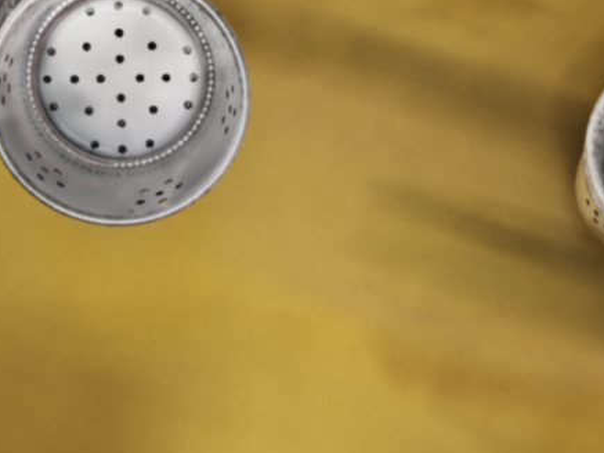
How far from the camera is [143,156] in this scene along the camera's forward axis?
0.388 meters

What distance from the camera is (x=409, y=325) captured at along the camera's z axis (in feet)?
1.586

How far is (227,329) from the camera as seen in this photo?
1.560 ft

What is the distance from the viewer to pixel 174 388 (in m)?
0.468

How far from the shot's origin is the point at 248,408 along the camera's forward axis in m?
0.469

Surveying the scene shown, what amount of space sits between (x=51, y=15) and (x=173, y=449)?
6.82 inches

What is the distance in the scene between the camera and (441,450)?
473 millimetres

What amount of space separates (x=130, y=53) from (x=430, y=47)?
0.172m

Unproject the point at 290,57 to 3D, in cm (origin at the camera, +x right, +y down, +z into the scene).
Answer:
(-0.5, -6.9, 50.5)

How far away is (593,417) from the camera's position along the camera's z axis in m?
0.482

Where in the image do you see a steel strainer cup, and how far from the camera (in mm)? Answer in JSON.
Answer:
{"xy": [223, 83], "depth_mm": 374}

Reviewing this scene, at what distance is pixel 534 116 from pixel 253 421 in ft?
0.550

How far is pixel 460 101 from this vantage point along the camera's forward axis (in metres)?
0.508

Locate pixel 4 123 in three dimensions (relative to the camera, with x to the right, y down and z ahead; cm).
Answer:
(-8.5, -2.9, 35.2)
